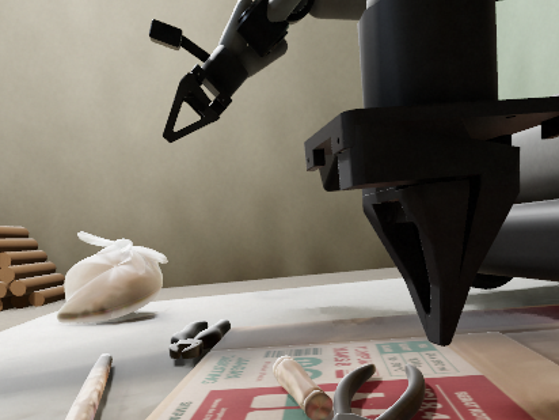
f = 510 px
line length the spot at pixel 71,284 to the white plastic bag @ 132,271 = 11.5 centimetres.
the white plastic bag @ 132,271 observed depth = 73.4 centimetres.
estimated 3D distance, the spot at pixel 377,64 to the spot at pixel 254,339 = 30.5 centimetres.
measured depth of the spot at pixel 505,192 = 21.5 centimetres.
